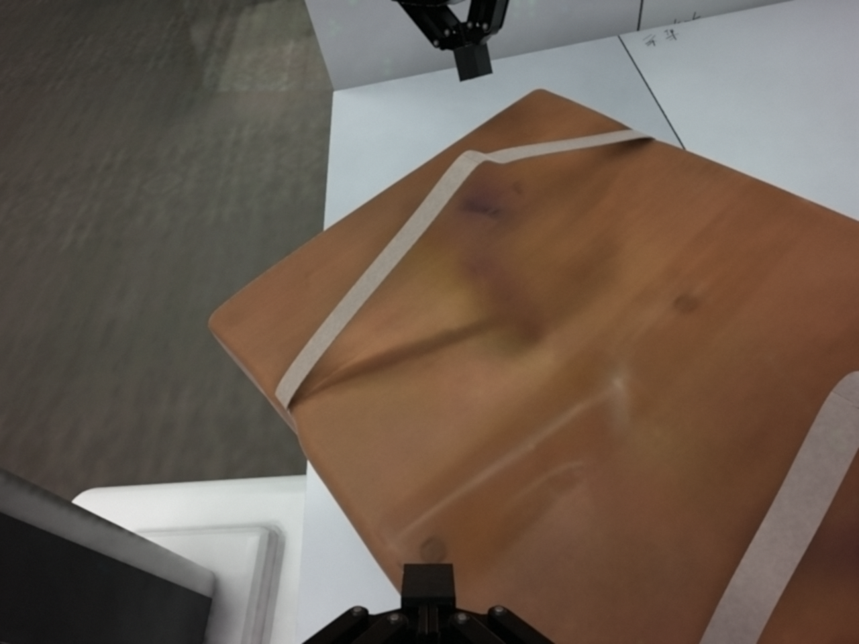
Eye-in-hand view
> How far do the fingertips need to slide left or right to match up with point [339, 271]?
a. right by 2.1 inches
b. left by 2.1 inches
b
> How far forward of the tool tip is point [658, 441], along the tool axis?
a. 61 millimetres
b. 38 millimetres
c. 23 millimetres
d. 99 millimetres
a
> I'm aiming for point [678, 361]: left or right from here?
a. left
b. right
b
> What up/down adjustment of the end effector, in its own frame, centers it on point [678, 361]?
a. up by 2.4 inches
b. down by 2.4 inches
a
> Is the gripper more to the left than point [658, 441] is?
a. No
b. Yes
b
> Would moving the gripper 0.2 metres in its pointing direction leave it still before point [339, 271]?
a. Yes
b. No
b
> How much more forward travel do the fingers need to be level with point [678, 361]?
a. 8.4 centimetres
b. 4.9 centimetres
a
